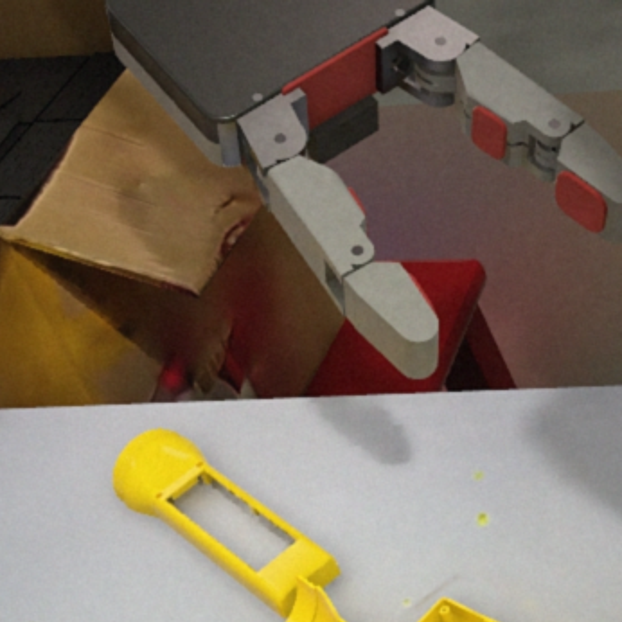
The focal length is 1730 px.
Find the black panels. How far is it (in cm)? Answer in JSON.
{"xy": [38, 90], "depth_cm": 139.1}
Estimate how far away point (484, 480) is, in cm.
91.6
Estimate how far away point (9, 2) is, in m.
1.42
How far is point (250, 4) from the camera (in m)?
0.90
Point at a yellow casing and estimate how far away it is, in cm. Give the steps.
Position in the image: (142, 471)
Opposite edges: (199, 550), (247, 492)
Apparent span = √((247 − 199)² + (550 − 492)²) = 75 px
True span ≈ 4.1 cm
Distance = focal length × true span / apparent span = 1730 × 4.1 / 75 = 94.6 cm
